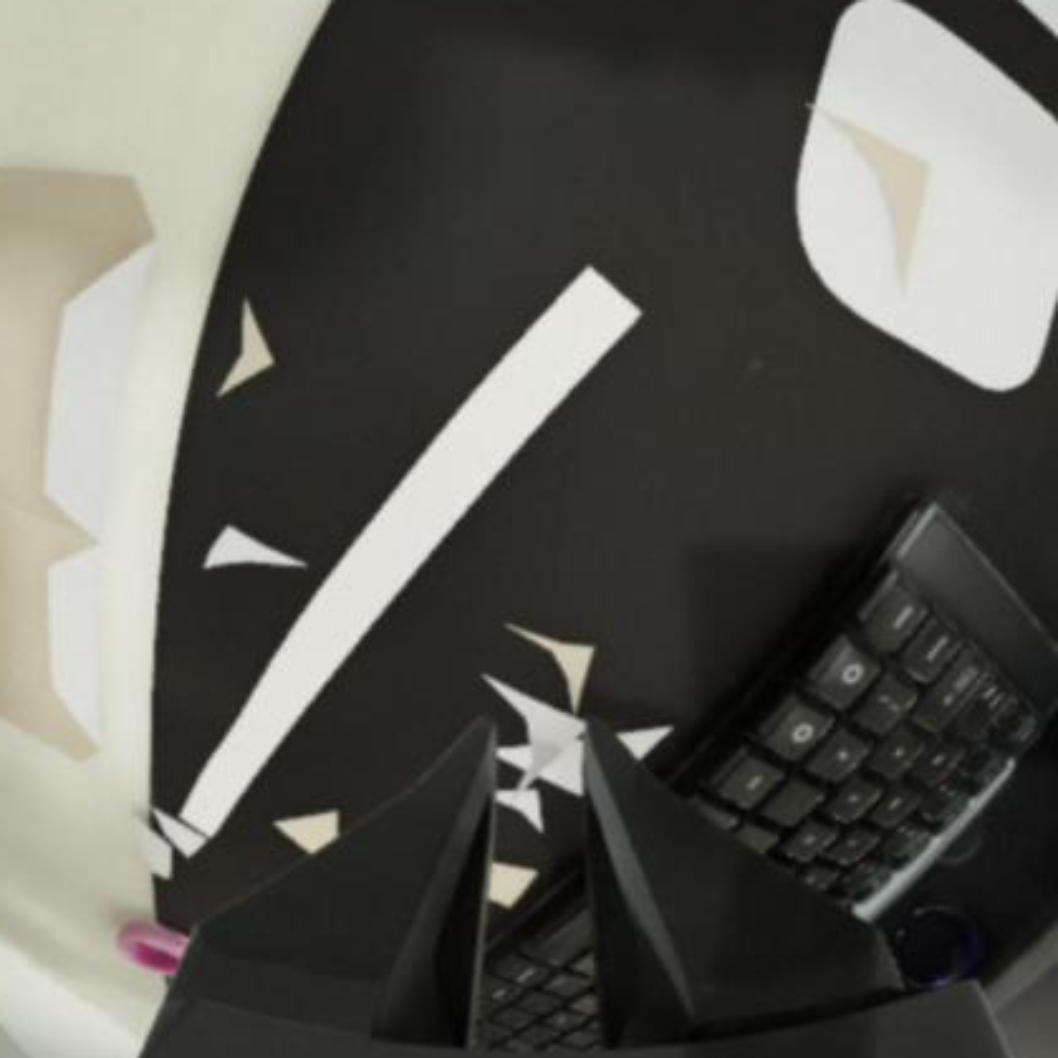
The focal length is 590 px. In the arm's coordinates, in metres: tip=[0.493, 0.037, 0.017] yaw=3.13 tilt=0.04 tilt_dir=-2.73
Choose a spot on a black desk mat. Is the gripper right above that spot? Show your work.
Black desk mat: pixel (486, 34)
Where the gripper would land: (535, 661)
Offset right in the picture: about -0.009 m
Offset up in the picture: about 0.141 m
Picture right, in the arm's axes = (cos(yaw), sin(yaw)) = (cos(3.13), sin(3.13)) = (-1.000, 0.012)
Picture up, in the arm's axes = (-sin(yaw), cos(yaw)) = (-0.012, -1.000)
Move = offset right * picture right + offset up * picture up = -0.009 * (-1.000, 0.012) + 0.141 * (-0.012, -1.000) = (0.007, -0.141) m
New position = tip + move = (0.493, 0.037) + (0.007, -0.141) = (0.500, -0.104) m
Distance to move = sqrt(0.007^2 + (-0.141)^2) = 0.141 m
Lined up (within 0.02 m)? 0.141 >= 0.02, so no
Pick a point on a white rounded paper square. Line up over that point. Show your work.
White rounded paper square: pixel (996, 304)
Where the gripper would land: (535, 661)
Offset right in the picture: about 0.114 m
Offset up in the picture: about 0.094 m
Picture right, in the arm's axes = (cos(yaw), sin(yaw)) = (cos(3.13), sin(3.13)) = (-1.000, 0.012)
Picture up, in the arm's axes = (-sin(yaw), cos(yaw)) = (-0.012, -1.000)
Move = offset right * picture right + offset up * picture up = 0.114 * (-1.000, 0.012) + 0.094 * (-0.012, -1.000) = (-0.115, -0.093) m
New position = tip + move = (0.493, 0.037) + (-0.115, -0.093) = (0.378, -0.056) m
Distance to move = sqrt((-0.115)^2 + (-0.093)^2) = 0.148 m
Lined up before the move (within 0.02 m)? 0.148 >= 0.02, so no
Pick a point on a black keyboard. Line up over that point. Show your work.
Black keyboard: pixel (857, 789)
Where the gripper would land: (535, 661)
Offset right in the picture: about 0.089 m
Offset up in the picture: about -0.036 m
Picture right, in the arm's axes = (cos(yaw), sin(yaw)) = (cos(3.13), sin(3.13)) = (-1.000, 0.012)
Picture up, in the arm's axes = (-sin(yaw), cos(yaw)) = (-0.012, -1.000)
Move = offset right * picture right + offset up * picture up = 0.089 * (-1.000, 0.012) + (-0.036) * (-0.012, -1.000) = (-0.089, 0.037) m
New position = tip + move = (0.493, 0.037) + (-0.089, 0.037) = (0.404, 0.074) m
Distance to move = sqrt((-0.089)^2 + 0.037^2) = 0.096 m
Lined up before the move (within 0.02 m)? 0.096 >= 0.02, so no
